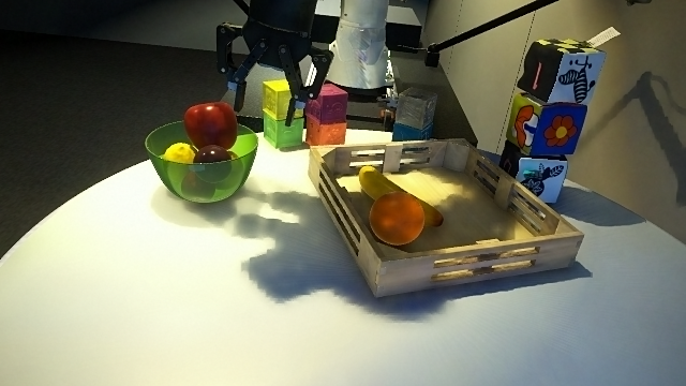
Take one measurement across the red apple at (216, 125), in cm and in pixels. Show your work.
Physical span ≈ 7.3 cm
Endpoints: (184, 125), (237, 125)
Span in the image = 237 - 184 = 53 px
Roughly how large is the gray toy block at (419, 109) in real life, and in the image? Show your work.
Physical span ≈ 7.0 cm
Endpoints: (397, 104), (433, 112)
Span in the image = sqrt((433 - 397)^2 + (112 - 104)^2) = 37 px
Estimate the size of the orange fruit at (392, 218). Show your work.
Physical span ≈ 6.8 cm
Endpoints: (370, 218), (424, 218)
Span in the image = 424 - 370 = 54 px
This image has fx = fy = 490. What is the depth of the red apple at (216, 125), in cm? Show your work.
Distance from the camera = focal length * physical span / span in the image = 490 * 7.3 / 53 = 67.5 cm
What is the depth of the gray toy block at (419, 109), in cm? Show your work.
Distance from the camera = focal length * physical span / span in the image = 490 * 7.0 / 37 = 92.7 cm
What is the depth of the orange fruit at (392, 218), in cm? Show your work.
Distance from the camera = focal length * physical span / span in the image = 490 * 6.8 / 54 = 61.7 cm
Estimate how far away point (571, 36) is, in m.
1.806
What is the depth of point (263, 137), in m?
0.912
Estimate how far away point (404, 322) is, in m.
0.529
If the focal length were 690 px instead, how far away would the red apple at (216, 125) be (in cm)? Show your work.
Distance from the camera = focal length * physical span / span in the image = 690 * 7.3 / 53 = 95.0 cm
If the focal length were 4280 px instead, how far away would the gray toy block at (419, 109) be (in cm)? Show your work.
Distance from the camera = focal length * physical span / span in the image = 4280 * 7.0 / 37 = 809.7 cm
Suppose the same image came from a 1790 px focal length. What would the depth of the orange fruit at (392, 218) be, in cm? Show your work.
Distance from the camera = focal length * physical span / span in the image = 1790 * 6.8 / 54 = 225.4 cm
